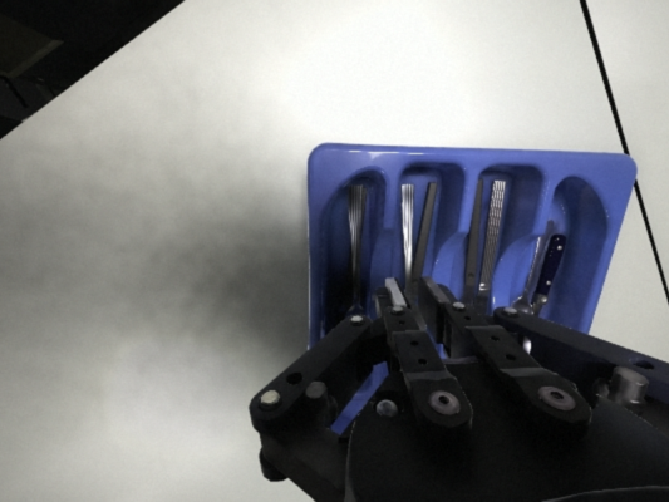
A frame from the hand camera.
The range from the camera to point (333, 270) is 30.7 cm.
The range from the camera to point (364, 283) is 30.9 cm.
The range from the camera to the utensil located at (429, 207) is 27.4 cm.
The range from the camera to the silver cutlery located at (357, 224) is 28.0 cm.
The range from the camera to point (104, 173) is 29.1 cm.
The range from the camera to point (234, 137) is 27.7 cm.
